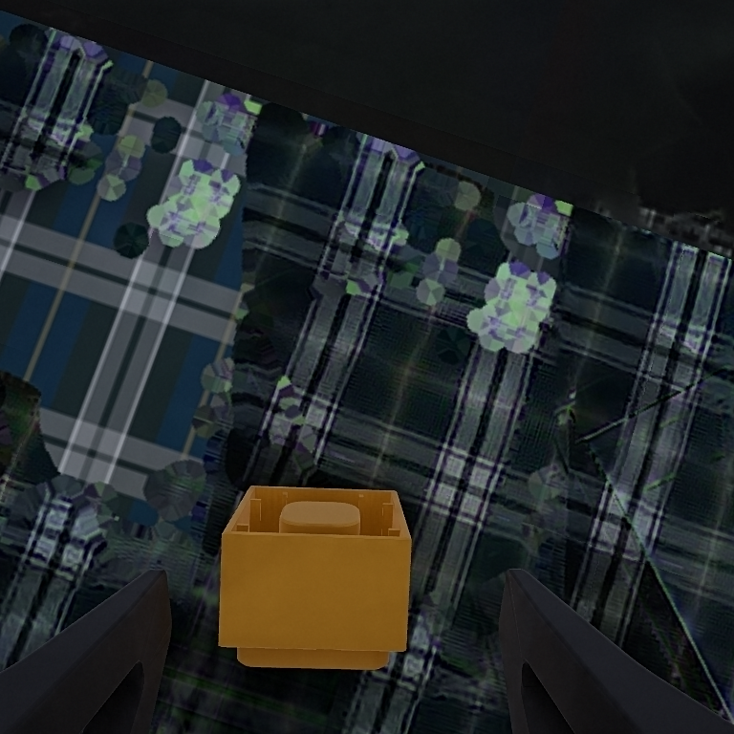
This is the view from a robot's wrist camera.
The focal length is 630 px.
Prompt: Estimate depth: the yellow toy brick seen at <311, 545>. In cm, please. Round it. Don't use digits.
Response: ten centimetres

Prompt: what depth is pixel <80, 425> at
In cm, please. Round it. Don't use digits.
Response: fourteen centimetres

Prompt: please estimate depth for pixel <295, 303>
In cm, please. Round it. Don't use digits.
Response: fourteen centimetres

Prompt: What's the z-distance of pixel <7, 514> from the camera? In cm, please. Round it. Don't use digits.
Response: fourteen centimetres

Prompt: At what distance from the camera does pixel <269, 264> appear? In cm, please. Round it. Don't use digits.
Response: fourteen centimetres

